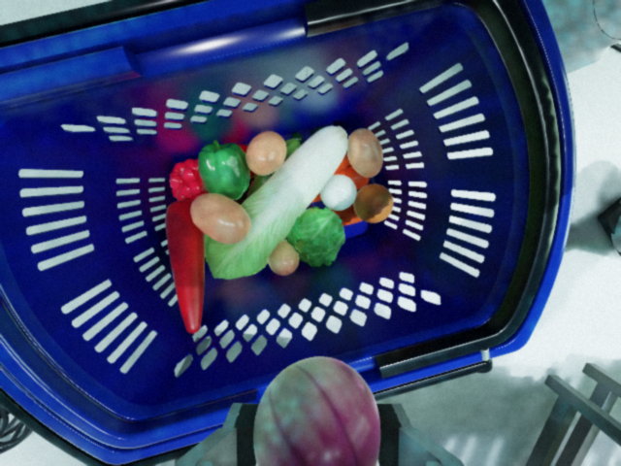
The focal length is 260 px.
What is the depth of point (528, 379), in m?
0.707
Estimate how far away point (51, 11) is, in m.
0.423
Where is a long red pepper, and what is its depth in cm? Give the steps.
Pixel: (183, 274)
Endpoints: (180, 200), (198, 331)
Size in pixels = sqrt((198 - 180)^2 + (331 - 200)^2) = 132 px
Physical size ≈ 18.3 cm
Distance from the camera = focal length * physical size / size in pixels = 260 * 18.3 / 132 = 36.0 cm
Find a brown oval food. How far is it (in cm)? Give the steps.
Pixel: (264, 153)
Endpoints: (252, 139), (279, 166)
Size in pixels = sqrt((279 - 252)^2 + (166 - 139)^2) = 38 px
Physical size ≈ 5.4 cm
Distance from the camera = focal length * physical size / size in pixels = 260 * 5.4 / 38 = 36.9 cm
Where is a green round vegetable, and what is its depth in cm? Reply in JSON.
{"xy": [322, 237], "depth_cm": 39.7}
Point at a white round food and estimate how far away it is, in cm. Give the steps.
Pixel: (342, 198)
Endpoints: (329, 208), (349, 177)
Size in pixels = sqrt((349 - 329)^2 + (208 - 177)^2) = 37 px
Physical size ≈ 5.9 cm
Distance from the camera = focal length * physical size / size in pixels = 260 * 5.9 / 37 = 41.5 cm
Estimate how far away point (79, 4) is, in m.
0.424
